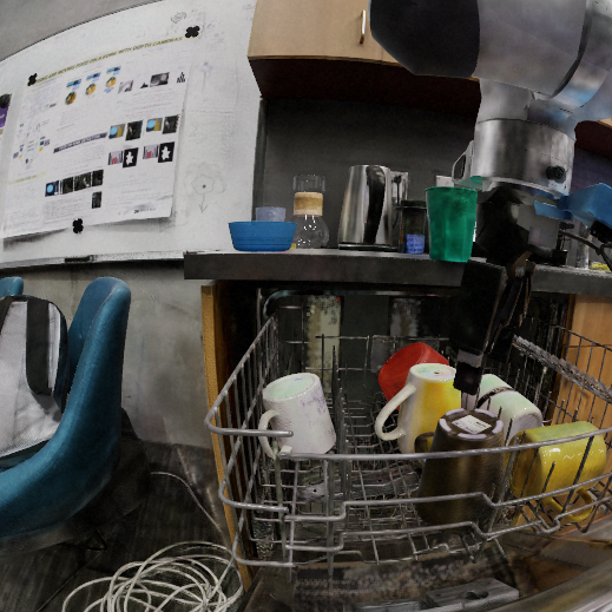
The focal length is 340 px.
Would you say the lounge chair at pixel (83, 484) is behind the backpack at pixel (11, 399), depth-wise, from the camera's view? No.
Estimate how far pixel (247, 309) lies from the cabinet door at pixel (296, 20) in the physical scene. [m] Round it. A string stretched from the cabinet door at pixel (296, 20) to pixel (247, 309) would measure 0.76 m.
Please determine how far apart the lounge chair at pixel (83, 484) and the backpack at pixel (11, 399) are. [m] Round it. The distance of the lounge chair at pixel (83, 484) from the backpack at pixel (11, 399) is about 0.39 m.
